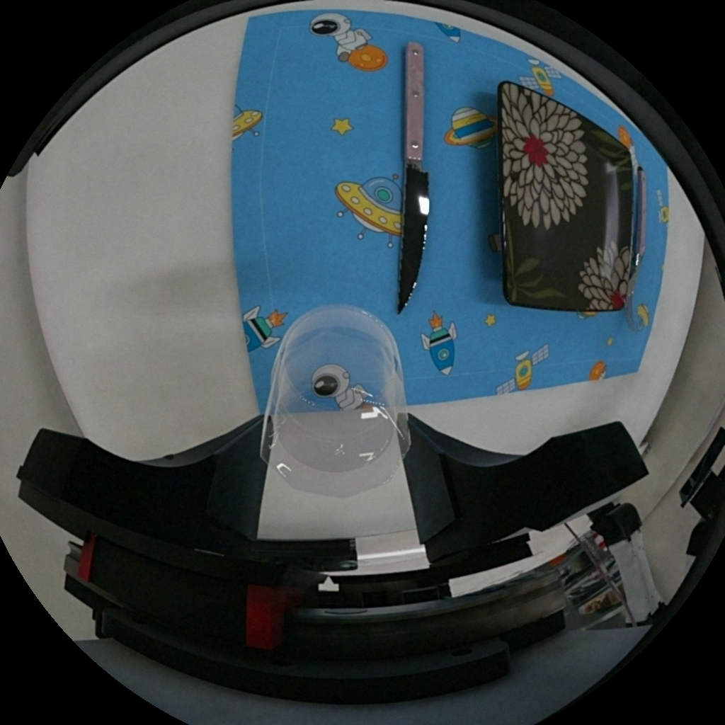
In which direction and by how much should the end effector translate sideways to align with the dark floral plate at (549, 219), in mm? 185 millimetres to the right
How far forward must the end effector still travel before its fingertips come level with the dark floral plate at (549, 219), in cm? roughly 12.7 centimetres
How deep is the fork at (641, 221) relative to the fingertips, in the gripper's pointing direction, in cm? roughly 15.2 centimetres
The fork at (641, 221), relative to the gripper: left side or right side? right
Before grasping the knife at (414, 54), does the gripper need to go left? no
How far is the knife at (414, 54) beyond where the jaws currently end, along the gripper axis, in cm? roughly 16.2 centimetres
